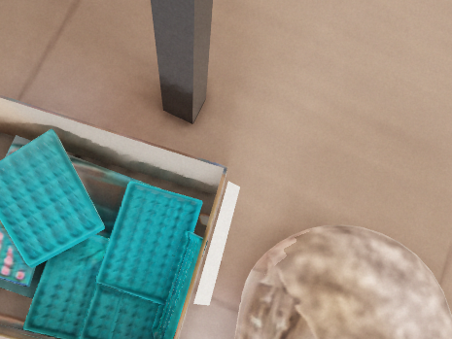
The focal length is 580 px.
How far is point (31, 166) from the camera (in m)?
0.629
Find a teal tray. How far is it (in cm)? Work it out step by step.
Location: (22, 201)
Endpoints: (13, 152), (70, 247)
Size in pixels = √((70 − 13)² + (247 − 152)²) = 111 px
Physical size ≈ 12.1 cm
Depth = focal length × physical size / size in pixels = 580 × 12.1 / 111 = 63.2 cm
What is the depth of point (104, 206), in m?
0.685
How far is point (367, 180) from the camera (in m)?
0.801
